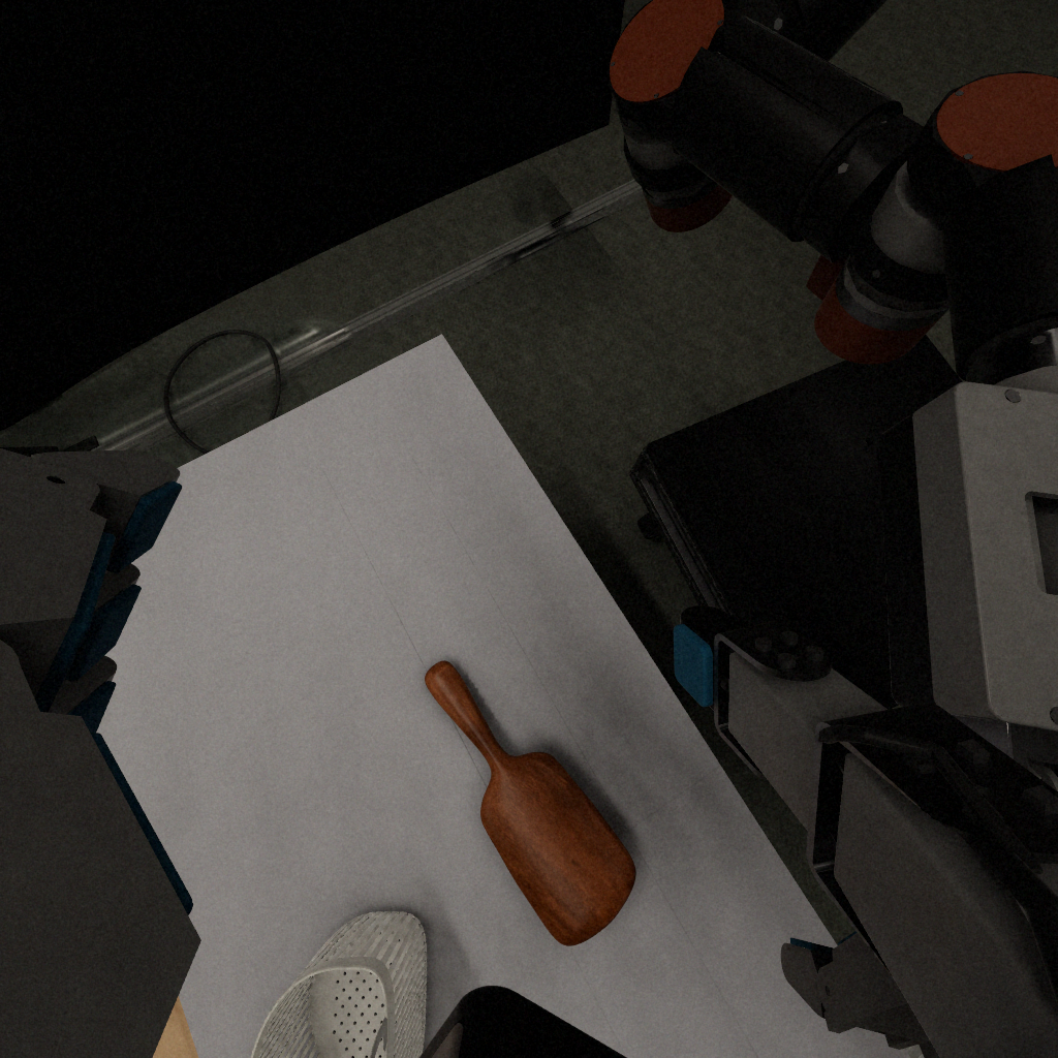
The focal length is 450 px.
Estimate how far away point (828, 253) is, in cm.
29.1
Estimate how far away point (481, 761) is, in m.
0.418
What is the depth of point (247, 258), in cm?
120.1
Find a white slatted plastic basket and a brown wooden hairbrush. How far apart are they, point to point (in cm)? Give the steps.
White slatted plastic basket: at (350, 945), depth ≈ 37.9 cm
Brown wooden hairbrush: at (550, 815), depth ≈ 36.8 cm
Difference across the image ≈ 20.5 cm
Depth difference = 37.9 − 36.8 = 1.1 cm
Total distance = √(difference across the image² + depth difference²) = √(20.5² + 1.1²) = 20.5 cm
